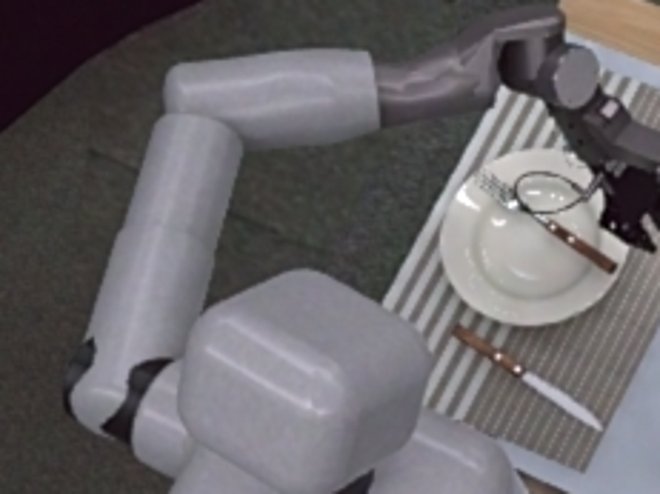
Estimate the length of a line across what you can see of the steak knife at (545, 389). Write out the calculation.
Real span ≈ 20.1 cm
Opposite edges: (453, 328), (599, 424)
Span in the image = sqrt((599 - 453)^2 + (424 - 328)^2) = 175 px
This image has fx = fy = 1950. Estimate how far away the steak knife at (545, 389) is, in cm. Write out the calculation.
Depth = focal length * real span / span in the image = 1950 * 20.1 / 175 = 224.0 cm
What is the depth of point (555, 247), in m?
2.215
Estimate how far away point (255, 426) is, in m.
1.372
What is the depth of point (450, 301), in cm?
221.8
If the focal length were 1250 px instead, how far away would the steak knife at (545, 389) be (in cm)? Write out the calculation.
Depth = focal length * real span / span in the image = 1250 * 20.1 / 175 = 143.6 cm
